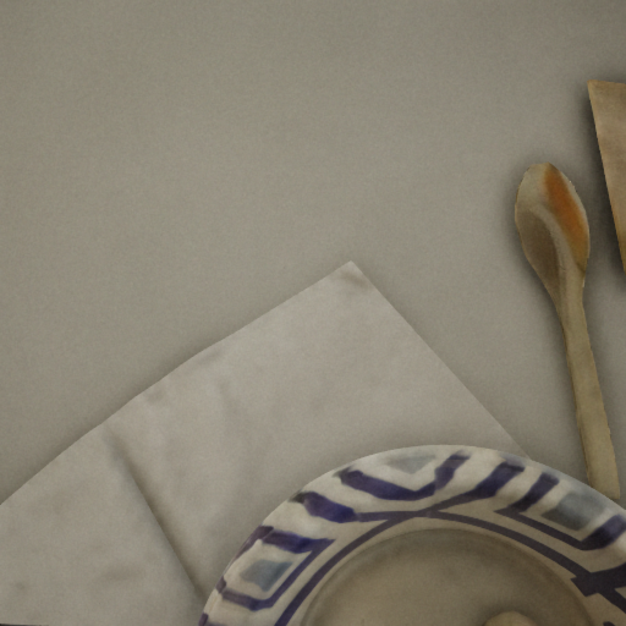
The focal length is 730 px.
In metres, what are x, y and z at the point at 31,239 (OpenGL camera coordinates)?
(-0.112, 0.029, -0.289)

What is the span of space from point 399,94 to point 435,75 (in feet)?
0.053

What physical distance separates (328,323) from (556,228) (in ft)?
0.290

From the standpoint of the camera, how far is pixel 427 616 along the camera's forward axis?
233 millimetres

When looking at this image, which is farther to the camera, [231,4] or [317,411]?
[231,4]

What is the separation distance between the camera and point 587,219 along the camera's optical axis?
0.256m

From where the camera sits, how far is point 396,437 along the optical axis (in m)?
0.251

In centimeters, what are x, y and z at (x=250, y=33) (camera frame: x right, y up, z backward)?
(-2.6, 11.4, -29.9)

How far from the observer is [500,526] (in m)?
0.221

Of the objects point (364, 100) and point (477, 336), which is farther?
point (364, 100)

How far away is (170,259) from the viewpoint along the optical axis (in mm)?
279

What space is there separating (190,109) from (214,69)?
20 mm

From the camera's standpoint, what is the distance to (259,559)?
0.677 ft

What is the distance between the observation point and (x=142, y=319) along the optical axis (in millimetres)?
274

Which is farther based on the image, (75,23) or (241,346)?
(75,23)

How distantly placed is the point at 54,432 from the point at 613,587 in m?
0.193

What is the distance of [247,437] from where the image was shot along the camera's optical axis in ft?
0.839

